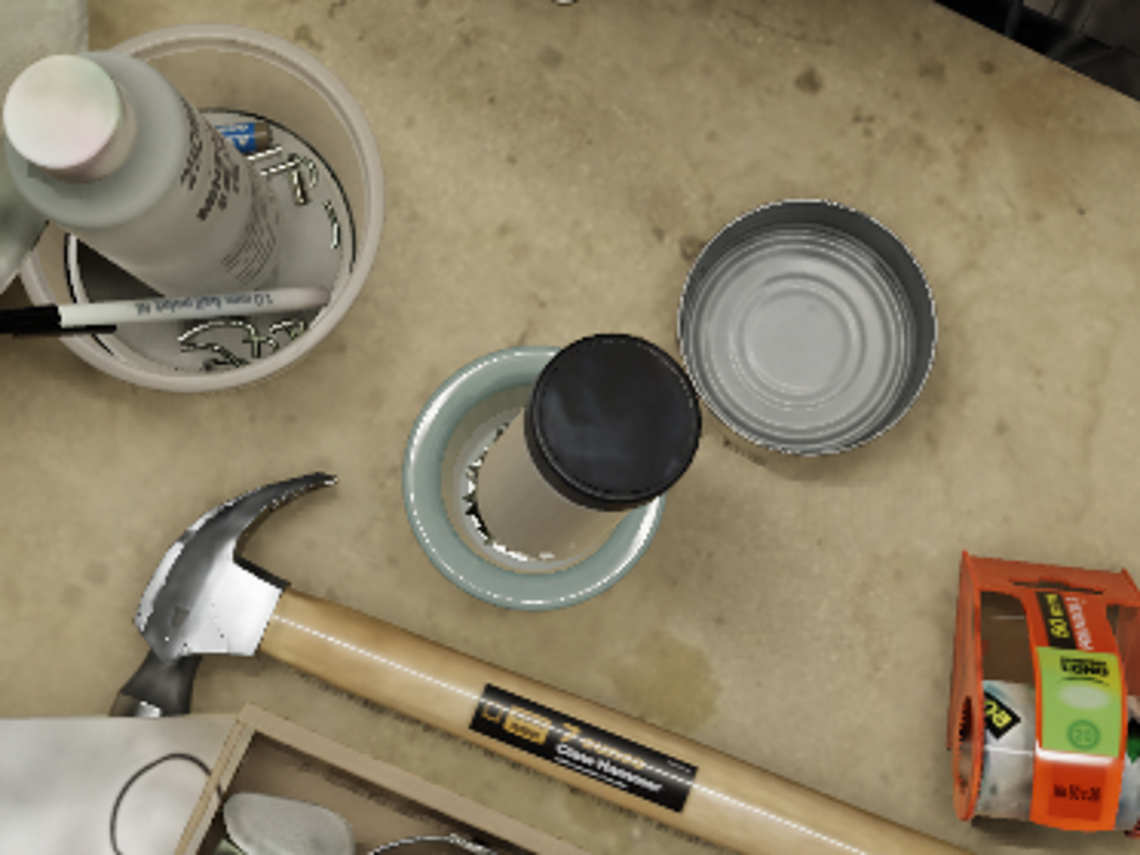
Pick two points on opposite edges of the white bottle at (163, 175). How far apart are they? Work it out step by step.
Real size ≈ 5.1 cm
Endpoints: (99, 254), (208, 122)
Size in the image = √((208 − 99)² + (254 − 122)²) = 171 px
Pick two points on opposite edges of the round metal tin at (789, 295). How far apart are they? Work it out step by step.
Real size ≈ 8.9 cm
Endpoints: (747, 211), (863, 443)
Size in the image = √((863 − 747)² + (443 − 211)²) = 259 px
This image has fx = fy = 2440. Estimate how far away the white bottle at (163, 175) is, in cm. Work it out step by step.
Depth = focal length × real size / size in the image = 2440 × 5.1 / 171 = 72.8 cm
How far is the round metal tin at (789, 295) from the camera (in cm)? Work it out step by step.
Depth = focal length × real size / size in the image = 2440 × 8.9 / 259 = 83.8 cm
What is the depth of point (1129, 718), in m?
0.762
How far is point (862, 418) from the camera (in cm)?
83.2
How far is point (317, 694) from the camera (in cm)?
80.5
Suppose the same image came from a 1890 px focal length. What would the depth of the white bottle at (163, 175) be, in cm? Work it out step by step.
Depth = focal length × real size / size in the image = 1890 × 5.1 / 171 = 56.4 cm
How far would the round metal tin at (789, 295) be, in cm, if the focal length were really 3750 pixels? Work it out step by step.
Depth = focal length × real size / size in the image = 3750 × 8.9 / 259 = 128.9 cm
